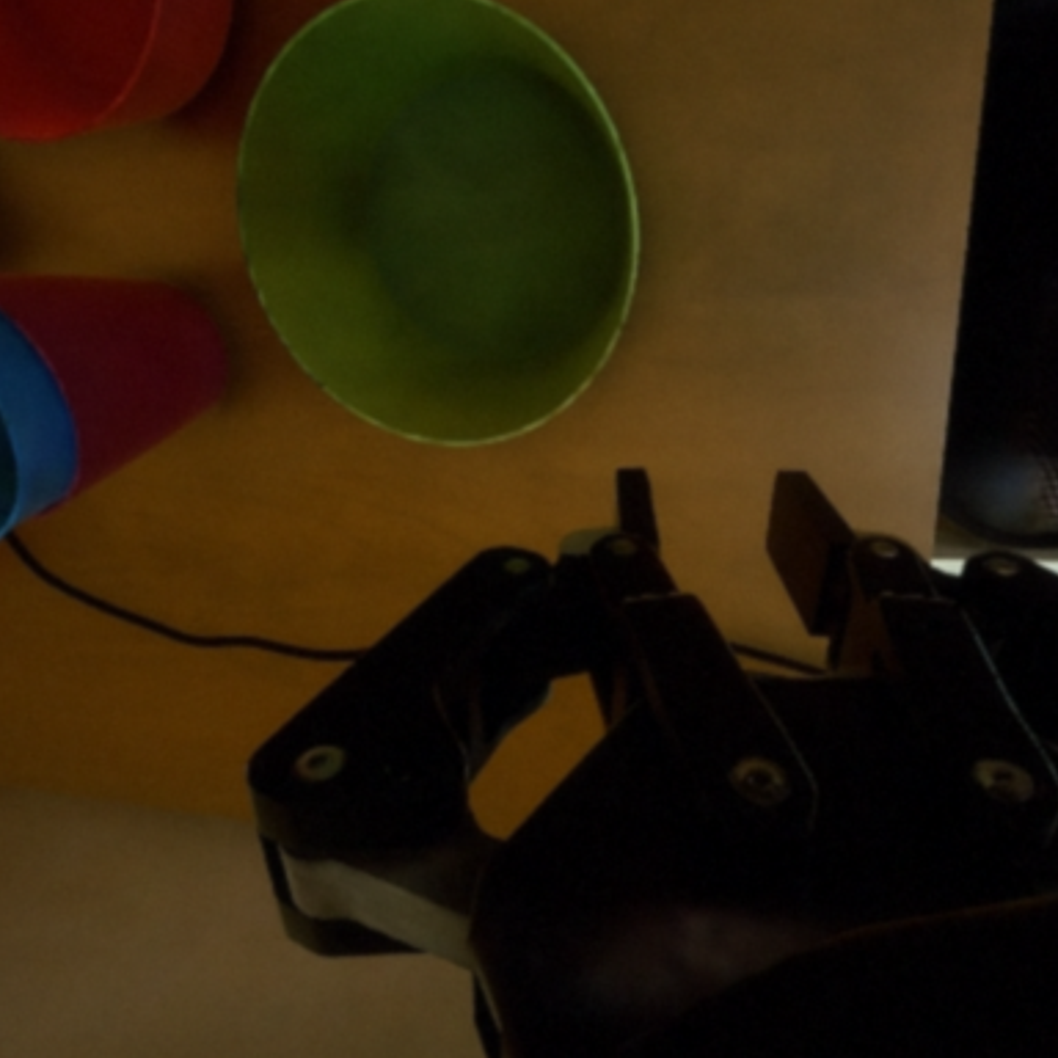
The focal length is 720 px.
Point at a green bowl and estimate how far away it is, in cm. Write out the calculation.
Location: (464, 224)
Opposite edges: (262, 302), (613, 126)
Size in the image = sqrt((613 - 262)^2 + (302 - 126)^2) = 393 px
Real size ≈ 12.0 cm
Distance = focal length * real size / size in the image = 720 * 12.0 / 393 = 22.0 cm
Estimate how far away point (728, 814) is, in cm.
7.1
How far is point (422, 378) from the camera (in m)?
0.252
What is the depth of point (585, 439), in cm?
26.7
